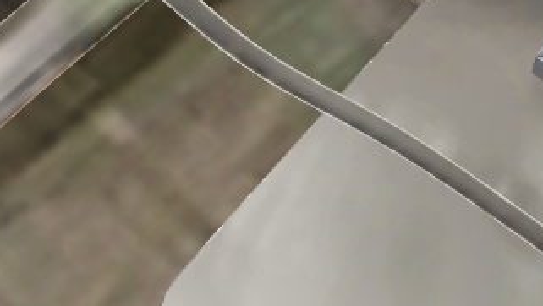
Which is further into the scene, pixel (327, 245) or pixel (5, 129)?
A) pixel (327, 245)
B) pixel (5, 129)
B
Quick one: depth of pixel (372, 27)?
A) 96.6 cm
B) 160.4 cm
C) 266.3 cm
B
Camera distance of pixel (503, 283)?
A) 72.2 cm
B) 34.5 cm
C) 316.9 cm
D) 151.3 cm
A
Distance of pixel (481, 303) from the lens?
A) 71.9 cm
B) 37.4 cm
A
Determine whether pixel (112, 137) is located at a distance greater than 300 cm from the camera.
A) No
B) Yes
A
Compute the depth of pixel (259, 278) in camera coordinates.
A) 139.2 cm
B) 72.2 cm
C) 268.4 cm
B
